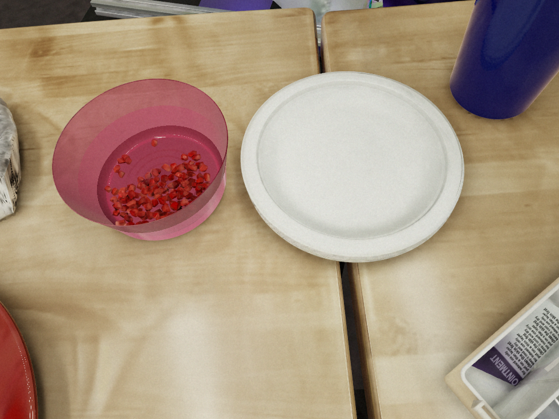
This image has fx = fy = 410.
> Pixel (537, 219) — depth in mm?
Roughly 285 millimeters.
> What distance is pixel (76, 276) from the camera at in mm?
The depth is 289 millimeters.
> What's the depth to the white plate at pixel (351, 181) in mm?
I'd say 292 millimeters.
> Need depth of the small red chunks at pixel (132, 209) from the camera. (Unit: mm)
The depth is 294 millimeters.
> Where along the depth axis is pixel (438, 38), counting from the camera in mm?
Estimated at 365 millimeters.
> Please determine how far apart the small red chunks at pixel (132, 209) and the white plate at pixel (351, 181) are. (Unit: mm)
Approximately 156 millimeters.
> Compute the norm of the vector from pixel (438, 38) to pixel (361, 127). (Unit: mm)
Somewhere around 130 millimeters.
